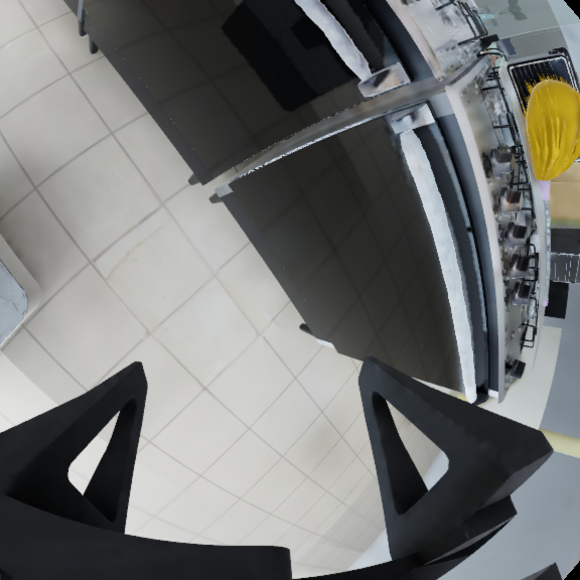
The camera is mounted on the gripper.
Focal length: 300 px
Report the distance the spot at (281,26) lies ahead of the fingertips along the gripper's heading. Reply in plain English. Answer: Around 35.0 centimetres forward.
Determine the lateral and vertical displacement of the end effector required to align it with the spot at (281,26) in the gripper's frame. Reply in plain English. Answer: The sideways and vertical offset from the gripper's axis to the spot at (281,26) is 4.9 centimetres right and 27.6 centimetres up.
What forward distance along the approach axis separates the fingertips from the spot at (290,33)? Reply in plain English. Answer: 34.6 centimetres.
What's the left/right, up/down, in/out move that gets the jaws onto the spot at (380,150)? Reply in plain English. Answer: The fingertips need to go 20.1 centimetres right, 9.4 centimetres up and 34.8 centimetres forward.
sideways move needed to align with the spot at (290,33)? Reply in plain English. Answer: For the spot at (290,33): 6.1 centimetres right.
